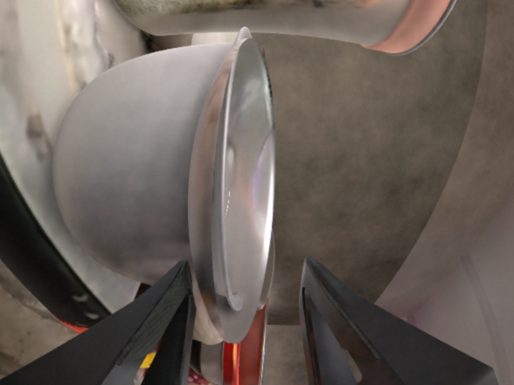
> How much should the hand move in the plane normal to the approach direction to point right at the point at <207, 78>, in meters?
left 0.019 m, up 0.073 m
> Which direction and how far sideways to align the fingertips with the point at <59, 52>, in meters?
left 0.145 m
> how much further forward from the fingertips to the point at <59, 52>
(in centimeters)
roughly 10.0 cm
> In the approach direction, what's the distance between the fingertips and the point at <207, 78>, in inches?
roughly 2.4 in
